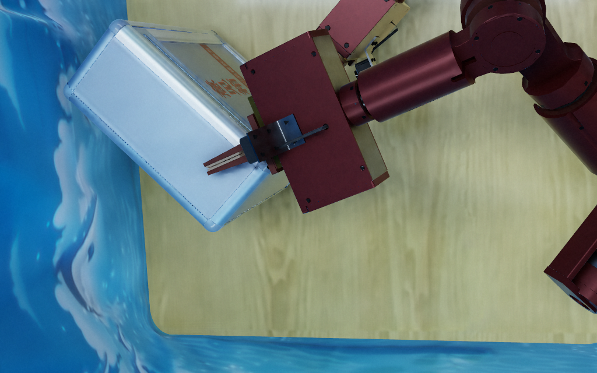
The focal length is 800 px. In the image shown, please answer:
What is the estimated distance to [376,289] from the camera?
104.2 cm

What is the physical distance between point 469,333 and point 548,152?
250 millimetres

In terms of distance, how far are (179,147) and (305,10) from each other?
1.054ft

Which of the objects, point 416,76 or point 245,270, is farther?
point 245,270

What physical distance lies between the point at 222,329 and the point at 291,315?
0.336 feet

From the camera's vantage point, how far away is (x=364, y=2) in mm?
780

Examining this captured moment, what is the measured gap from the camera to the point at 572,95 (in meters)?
0.67

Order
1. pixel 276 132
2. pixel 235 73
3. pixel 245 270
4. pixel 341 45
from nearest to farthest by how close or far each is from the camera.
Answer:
pixel 276 132
pixel 341 45
pixel 235 73
pixel 245 270

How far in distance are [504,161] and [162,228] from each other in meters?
0.46

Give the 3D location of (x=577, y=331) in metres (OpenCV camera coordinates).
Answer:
(0.345, 0.179, 0.990)

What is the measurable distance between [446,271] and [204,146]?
1.316 feet

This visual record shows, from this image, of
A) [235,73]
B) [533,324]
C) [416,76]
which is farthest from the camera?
[533,324]

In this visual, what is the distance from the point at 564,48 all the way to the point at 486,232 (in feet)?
1.22

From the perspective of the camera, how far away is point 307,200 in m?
0.70

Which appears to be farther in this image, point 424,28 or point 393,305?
point 393,305

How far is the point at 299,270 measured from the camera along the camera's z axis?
1.06m

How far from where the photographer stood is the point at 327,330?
3.498 ft

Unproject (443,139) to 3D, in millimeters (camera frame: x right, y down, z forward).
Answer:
(180, -59, 991)

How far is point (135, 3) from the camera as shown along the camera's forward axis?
1057mm

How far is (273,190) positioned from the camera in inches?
37.09

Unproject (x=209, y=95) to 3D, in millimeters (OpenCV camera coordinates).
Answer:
(-87, -88, 775)

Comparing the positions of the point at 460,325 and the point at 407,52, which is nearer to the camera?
the point at 407,52

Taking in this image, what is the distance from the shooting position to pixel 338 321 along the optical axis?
41.77 inches
